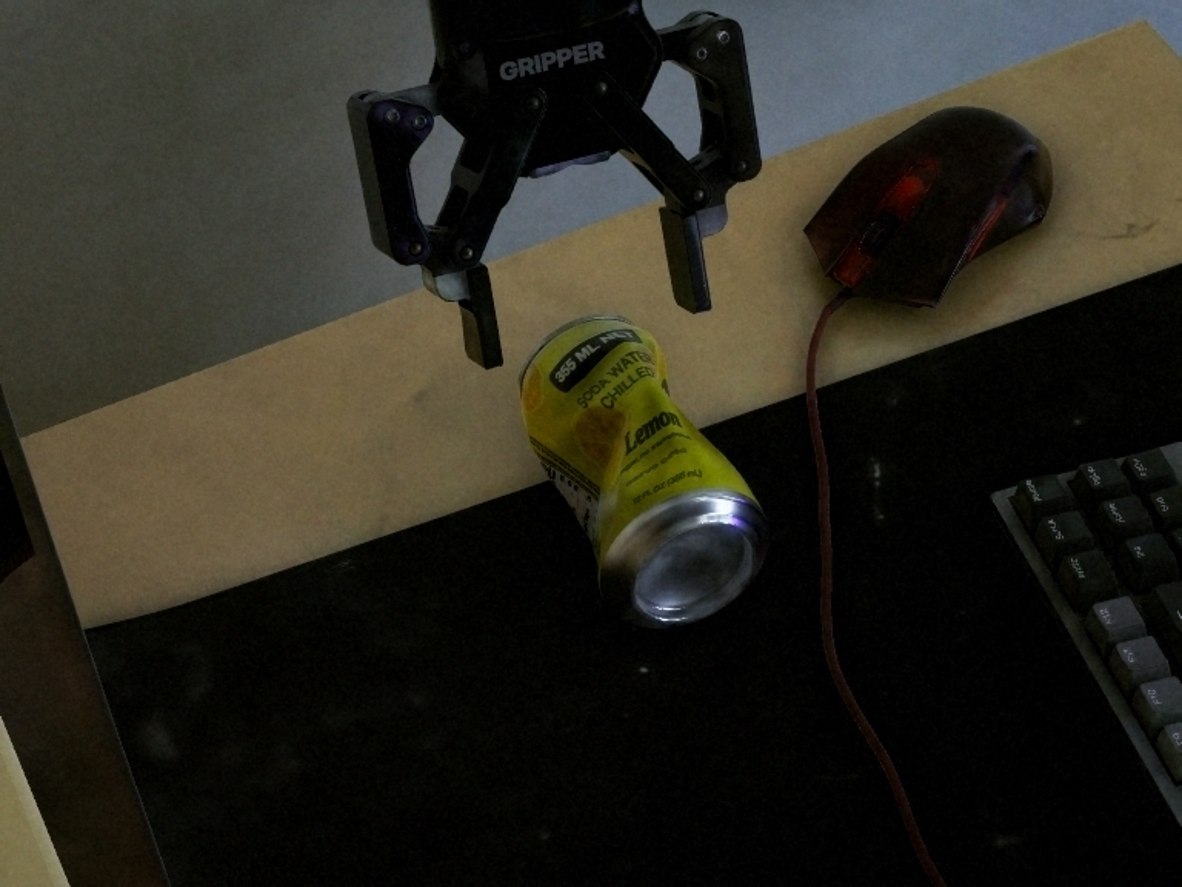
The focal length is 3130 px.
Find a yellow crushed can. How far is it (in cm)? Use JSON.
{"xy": [627, 492], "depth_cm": 112.7}
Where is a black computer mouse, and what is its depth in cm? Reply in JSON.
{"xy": [927, 204], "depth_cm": 126.2}
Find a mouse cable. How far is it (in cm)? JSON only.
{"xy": [810, 387], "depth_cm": 123.6}
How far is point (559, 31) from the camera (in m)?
1.067
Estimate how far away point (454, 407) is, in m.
1.253
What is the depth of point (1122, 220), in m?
1.295
